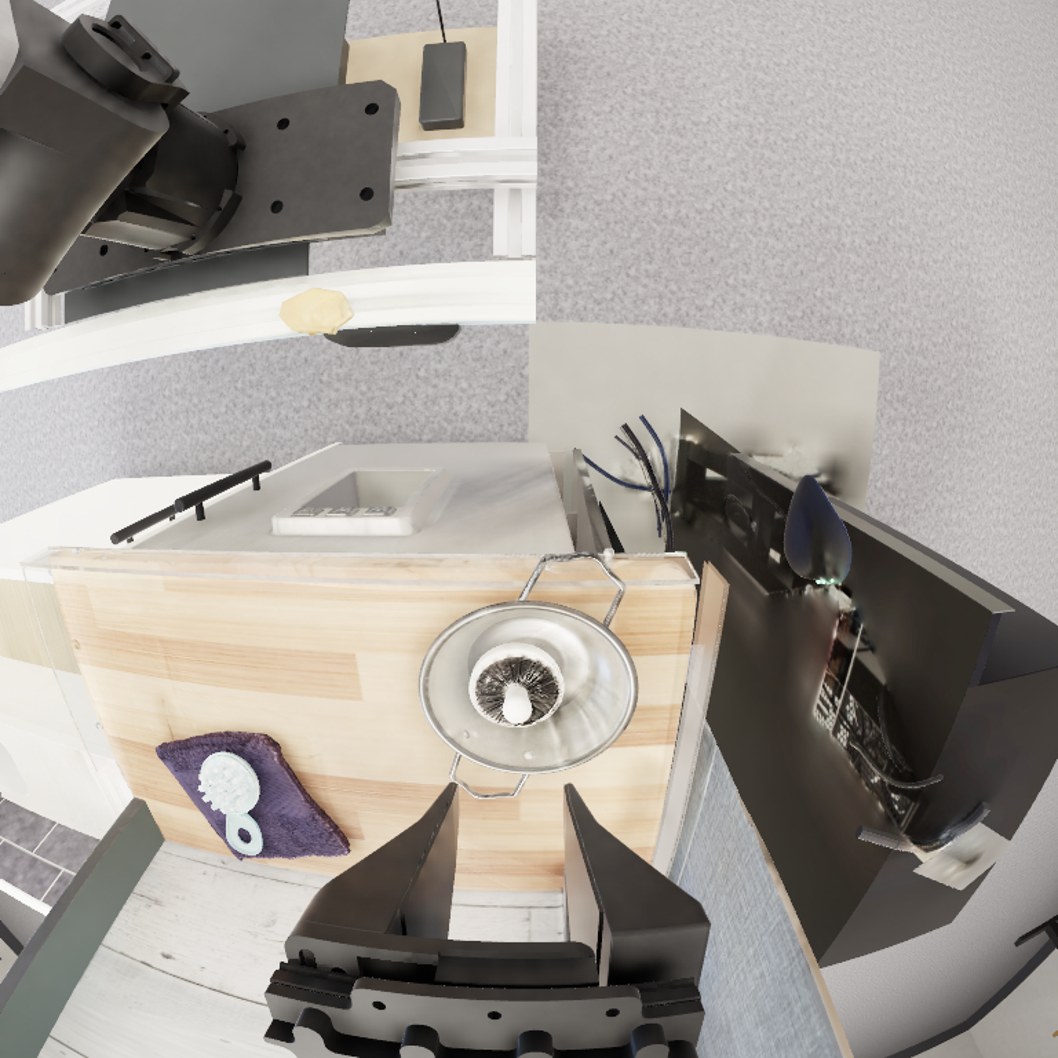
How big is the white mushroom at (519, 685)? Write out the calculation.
Actual span ≈ 4.5 cm
Opposite edges: (470, 685), (564, 685)
Apparent span = 564 - 470 = 94 px
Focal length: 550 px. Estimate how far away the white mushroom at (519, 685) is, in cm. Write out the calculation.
Distance from the camera = focal length * actual span / apparent span = 550 * 4.5 / 94 = 26.3 cm
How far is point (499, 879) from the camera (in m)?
0.328
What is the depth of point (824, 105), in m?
0.652
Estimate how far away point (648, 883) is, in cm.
10.2
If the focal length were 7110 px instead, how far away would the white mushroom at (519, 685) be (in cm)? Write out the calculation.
Distance from the camera = focal length * actual span / apparent span = 7110 * 4.5 / 94 = 340.4 cm
